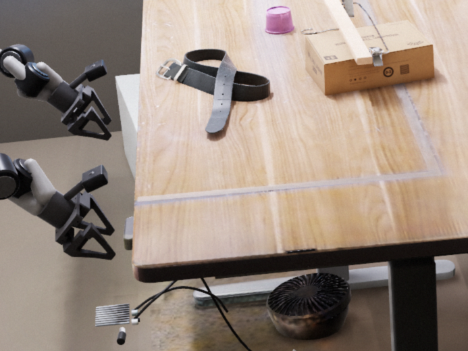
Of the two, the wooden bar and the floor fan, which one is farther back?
The floor fan, by depth.
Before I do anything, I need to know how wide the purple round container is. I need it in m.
Roughly 0.05 meters.
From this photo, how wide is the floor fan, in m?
Looks like 0.20 meters.
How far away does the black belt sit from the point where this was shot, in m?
That's 2.80 meters.
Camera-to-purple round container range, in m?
Maybe 3.07 meters.
